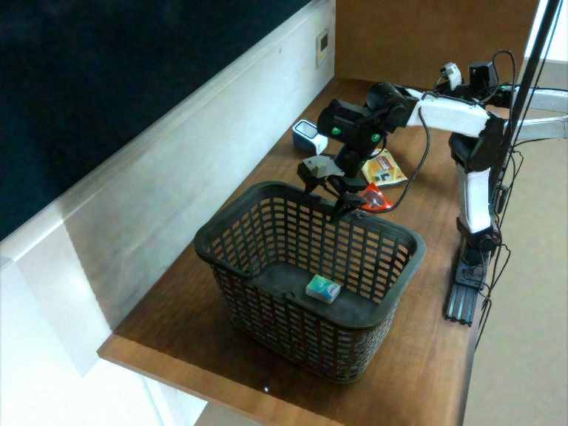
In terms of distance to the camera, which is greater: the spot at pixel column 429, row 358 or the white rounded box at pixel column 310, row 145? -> white rounded box at pixel column 310, row 145
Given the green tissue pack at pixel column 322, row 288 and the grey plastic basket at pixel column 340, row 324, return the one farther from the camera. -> green tissue pack
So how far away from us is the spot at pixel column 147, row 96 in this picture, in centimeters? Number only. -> 113.6
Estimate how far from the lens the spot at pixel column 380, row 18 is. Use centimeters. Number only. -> 202.1
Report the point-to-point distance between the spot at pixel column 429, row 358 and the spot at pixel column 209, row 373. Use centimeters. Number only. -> 49.6
